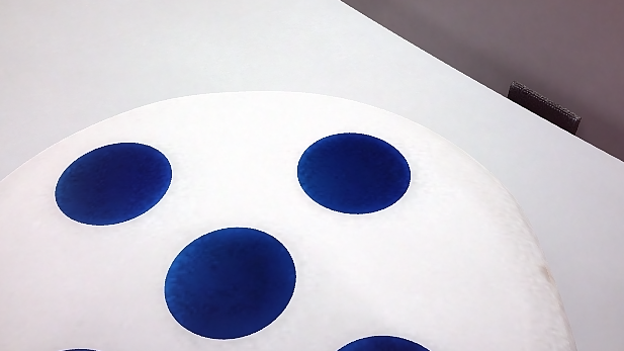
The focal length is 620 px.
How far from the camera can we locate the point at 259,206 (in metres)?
0.082

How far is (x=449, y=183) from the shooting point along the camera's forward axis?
8.4cm

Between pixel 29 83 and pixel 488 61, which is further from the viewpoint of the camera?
pixel 488 61

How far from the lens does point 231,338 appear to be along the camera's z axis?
0.069 meters

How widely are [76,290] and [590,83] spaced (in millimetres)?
628

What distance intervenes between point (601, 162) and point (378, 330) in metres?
0.184

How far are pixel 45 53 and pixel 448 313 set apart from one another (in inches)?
10.21

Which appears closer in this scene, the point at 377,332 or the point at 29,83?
the point at 377,332

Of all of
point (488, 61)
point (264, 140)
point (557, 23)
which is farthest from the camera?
point (488, 61)

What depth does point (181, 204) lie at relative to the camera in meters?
0.083

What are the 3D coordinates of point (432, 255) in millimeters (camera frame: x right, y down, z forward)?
(15, 10, 76)

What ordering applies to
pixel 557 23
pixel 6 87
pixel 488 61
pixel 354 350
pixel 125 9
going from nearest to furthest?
pixel 354 350 < pixel 6 87 < pixel 125 9 < pixel 557 23 < pixel 488 61

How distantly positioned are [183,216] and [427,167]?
0.034m

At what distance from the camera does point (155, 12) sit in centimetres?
30.2

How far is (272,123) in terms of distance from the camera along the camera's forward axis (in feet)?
0.308

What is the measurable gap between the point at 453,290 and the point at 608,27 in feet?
1.899

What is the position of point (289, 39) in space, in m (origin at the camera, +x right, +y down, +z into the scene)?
(-0.010, -0.062, 0.283)

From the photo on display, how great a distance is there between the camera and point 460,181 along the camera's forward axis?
8.5 cm

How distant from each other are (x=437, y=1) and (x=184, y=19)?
49.0 centimetres

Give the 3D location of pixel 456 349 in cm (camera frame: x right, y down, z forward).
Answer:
(1.6, 1.9, 6.7)

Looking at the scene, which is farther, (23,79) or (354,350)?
(23,79)

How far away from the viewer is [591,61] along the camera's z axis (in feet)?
1.967

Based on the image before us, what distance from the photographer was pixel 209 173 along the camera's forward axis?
0.285 ft
